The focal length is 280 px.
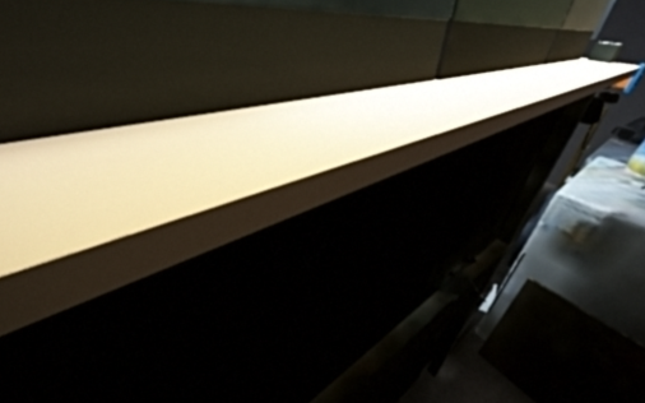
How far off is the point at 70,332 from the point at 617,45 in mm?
928

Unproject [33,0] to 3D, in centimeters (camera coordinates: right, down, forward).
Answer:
(-11.3, -7.9, 12.4)

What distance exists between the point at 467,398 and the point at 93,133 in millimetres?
1722

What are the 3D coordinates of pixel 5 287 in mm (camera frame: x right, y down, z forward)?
(-79, 22, 77)

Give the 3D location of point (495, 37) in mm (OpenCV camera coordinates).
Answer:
(215, -201, 332)

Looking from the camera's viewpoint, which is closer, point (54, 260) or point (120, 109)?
point (54, 260)

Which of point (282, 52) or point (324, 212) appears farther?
point (324, 212)

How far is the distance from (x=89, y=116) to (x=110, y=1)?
0.174 feet

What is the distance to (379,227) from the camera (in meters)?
0.350

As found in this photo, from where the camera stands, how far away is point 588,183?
1.068 meters

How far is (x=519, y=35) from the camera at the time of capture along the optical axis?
36.4 cm

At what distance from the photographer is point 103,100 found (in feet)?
0.491

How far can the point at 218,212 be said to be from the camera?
0.103m

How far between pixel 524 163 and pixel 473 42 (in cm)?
47.0

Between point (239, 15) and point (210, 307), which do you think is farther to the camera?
point (210, 307)

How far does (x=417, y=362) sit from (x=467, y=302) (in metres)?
0.320

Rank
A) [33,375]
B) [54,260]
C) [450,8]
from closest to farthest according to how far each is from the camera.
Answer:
[54,260] < [33,375] < [450,8]

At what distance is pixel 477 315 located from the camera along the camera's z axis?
164.5 centimetres

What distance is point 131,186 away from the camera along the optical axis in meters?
0.111

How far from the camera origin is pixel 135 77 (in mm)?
153

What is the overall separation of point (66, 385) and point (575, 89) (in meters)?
0.551

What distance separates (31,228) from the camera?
0.297 ft

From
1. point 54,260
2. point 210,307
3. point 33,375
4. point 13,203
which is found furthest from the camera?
point 210,307
